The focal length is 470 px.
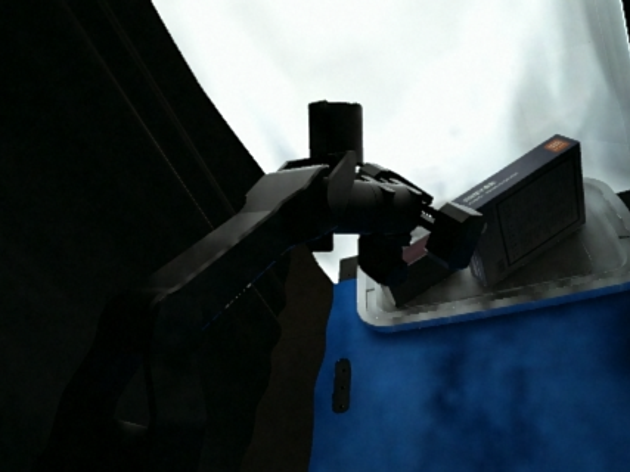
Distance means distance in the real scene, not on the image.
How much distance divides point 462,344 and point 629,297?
20.3cm

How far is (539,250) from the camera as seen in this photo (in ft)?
2.121

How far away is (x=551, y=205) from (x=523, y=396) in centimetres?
25.5

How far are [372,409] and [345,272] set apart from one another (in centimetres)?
26.7

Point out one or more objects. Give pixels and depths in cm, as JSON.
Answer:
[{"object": "white tray", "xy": [577, 258], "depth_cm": 62.1}, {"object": "calculator box", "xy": [518, 226], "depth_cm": 61.2}]

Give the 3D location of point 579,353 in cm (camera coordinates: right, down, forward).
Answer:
(30.1, 13.4, 52.9)

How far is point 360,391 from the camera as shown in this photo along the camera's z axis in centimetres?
60.4

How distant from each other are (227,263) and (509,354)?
0.407 m

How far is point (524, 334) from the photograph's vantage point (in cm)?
57.4

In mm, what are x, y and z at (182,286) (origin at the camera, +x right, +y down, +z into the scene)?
(-78, 30, 273)

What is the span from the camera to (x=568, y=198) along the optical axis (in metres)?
0.625

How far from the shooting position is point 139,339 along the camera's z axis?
0.254 m

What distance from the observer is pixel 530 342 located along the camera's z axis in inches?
22.12

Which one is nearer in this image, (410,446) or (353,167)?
(353,167)

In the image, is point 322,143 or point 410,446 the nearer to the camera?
point 322,143

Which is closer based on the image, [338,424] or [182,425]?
[182,425]

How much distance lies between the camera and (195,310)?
0.274 meters

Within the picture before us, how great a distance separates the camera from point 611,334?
53.0cm
